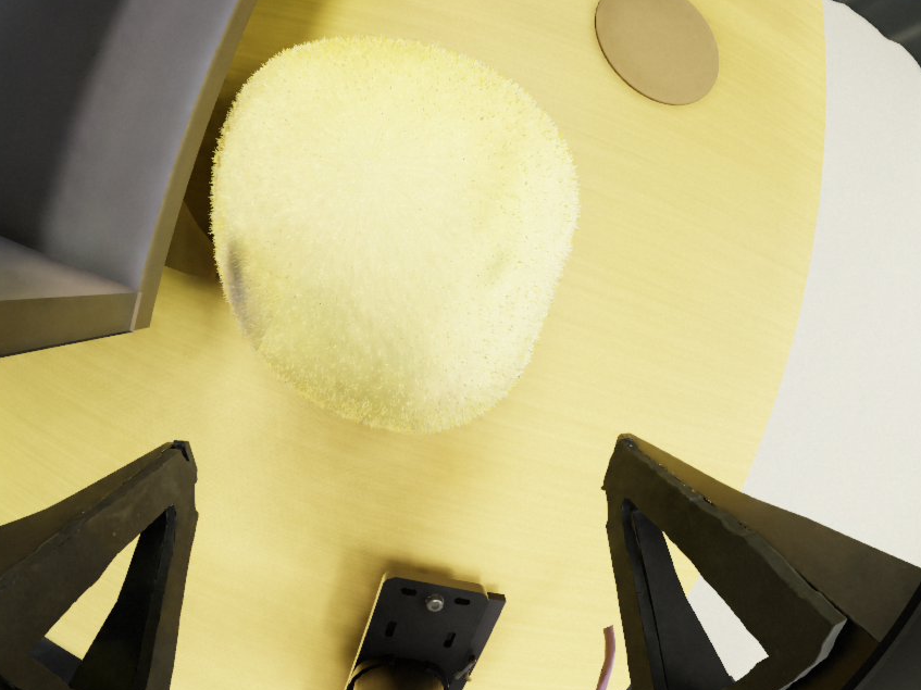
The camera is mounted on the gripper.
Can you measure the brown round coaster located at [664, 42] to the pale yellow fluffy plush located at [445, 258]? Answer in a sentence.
The brown round coaster located at [664, 42] and the pale yellow fluffy plush located at [445, 258] sit about 25.8 cm from each other.
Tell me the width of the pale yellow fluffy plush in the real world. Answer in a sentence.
The width across the pale yellow fluffy plush works out to 16.1 cm.
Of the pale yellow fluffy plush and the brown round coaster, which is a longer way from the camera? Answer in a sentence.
Comparing the pale yellow fluffy plush with the brown round coaster, the object at greater depth is the brown round coaster.
